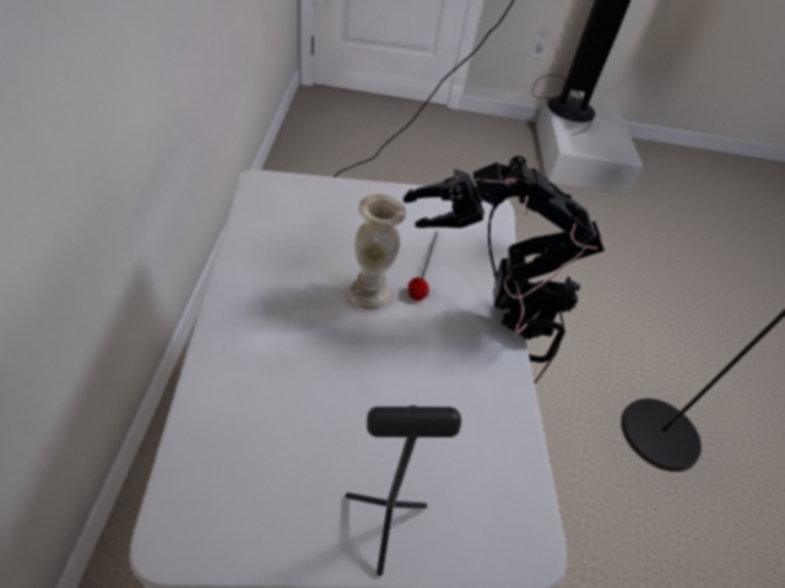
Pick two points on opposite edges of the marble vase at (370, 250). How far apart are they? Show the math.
Real span ≈ 6.8 cm
Opposite edges: (354, 249), (397, 254)
Span in the image = sqrt((397 - 354)^2 + (254 - 249)^2) = 43 px
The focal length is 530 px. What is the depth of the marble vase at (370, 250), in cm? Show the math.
Distance = focal length * real span / span in the image = 530 * 6.8 / 43 = 83.8 cm
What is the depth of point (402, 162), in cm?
264.8
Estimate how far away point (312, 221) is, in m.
1.07
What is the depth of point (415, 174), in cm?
259.0
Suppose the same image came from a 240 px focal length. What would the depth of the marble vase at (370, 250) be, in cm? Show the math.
Distance = focal length * real span / span in the image = 240 * 6.8 / 43 = 38.0 cm
